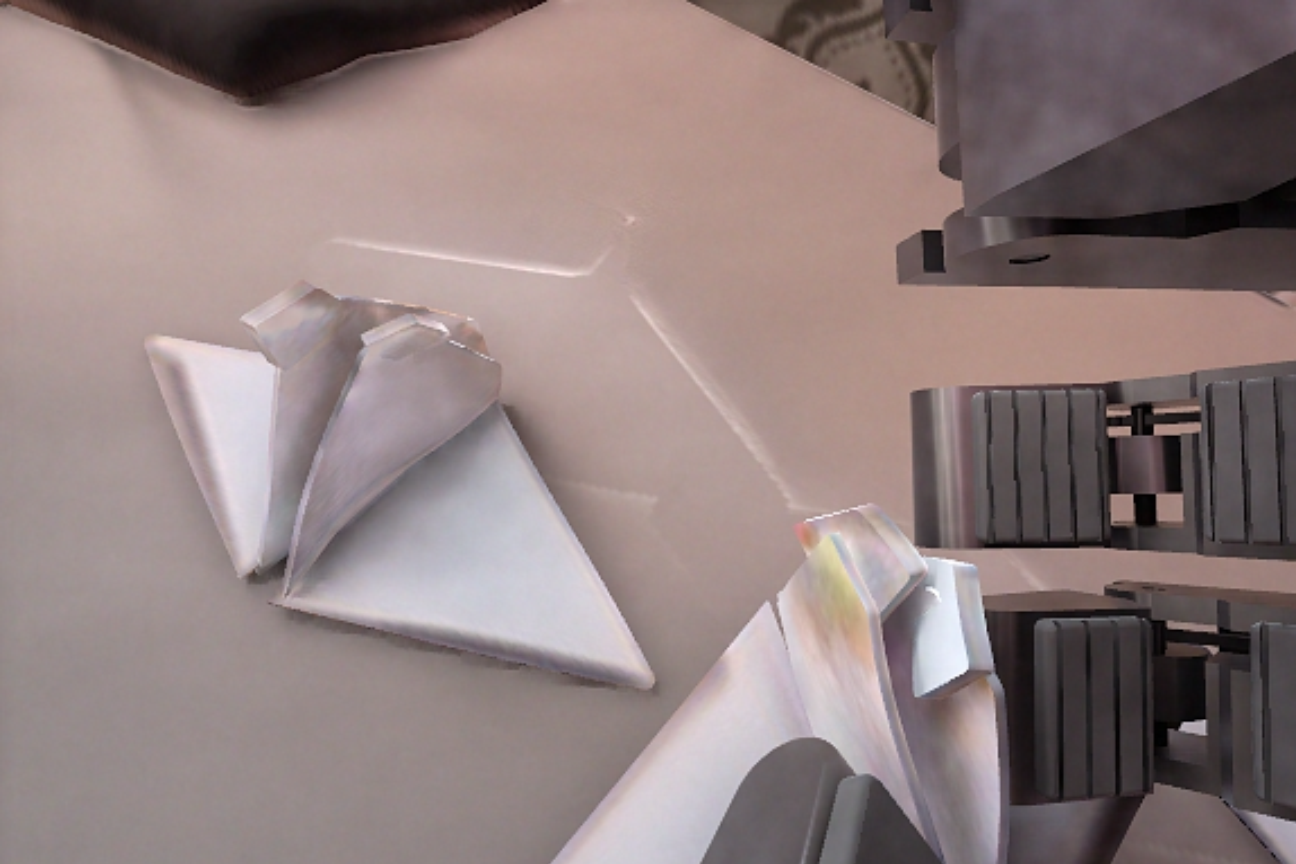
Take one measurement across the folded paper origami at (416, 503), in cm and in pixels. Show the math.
Actual size ≈ 5.5 cm
Opposite edges: (284, 569), (525, 450)
Size in pixels = sqrt((525 - 284)^2 + (569 - 450)^2) = 269 px
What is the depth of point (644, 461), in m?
0.193
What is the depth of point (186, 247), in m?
0.206
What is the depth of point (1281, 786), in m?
0.089
